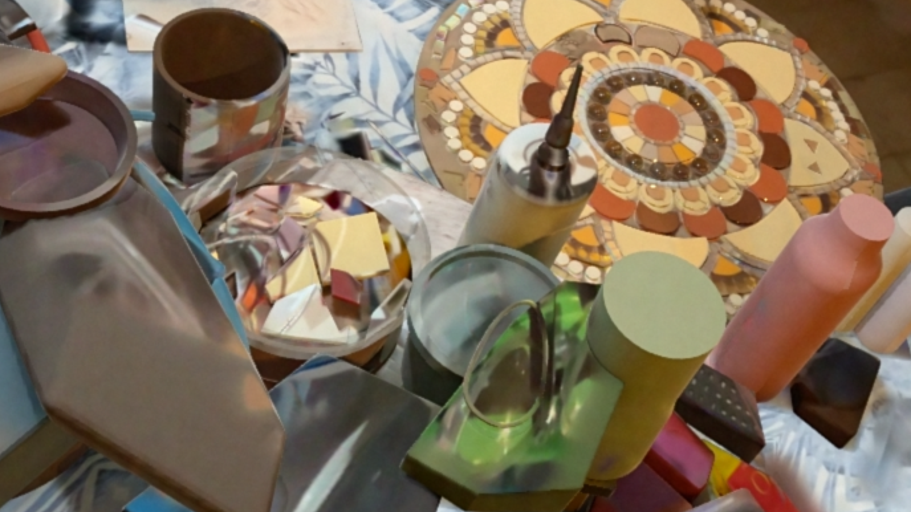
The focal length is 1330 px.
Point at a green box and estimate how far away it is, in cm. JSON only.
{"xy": [507, 427], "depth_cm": 86.8}
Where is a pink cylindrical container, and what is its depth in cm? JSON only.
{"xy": [797, 308], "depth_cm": 106.1}
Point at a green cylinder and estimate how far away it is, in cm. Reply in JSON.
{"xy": [650, 321], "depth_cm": 89.5}
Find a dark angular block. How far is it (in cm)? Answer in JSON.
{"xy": [832, 370], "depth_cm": 118.8}
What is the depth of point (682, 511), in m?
1.065
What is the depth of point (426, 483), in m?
0.870
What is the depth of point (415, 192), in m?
1.194
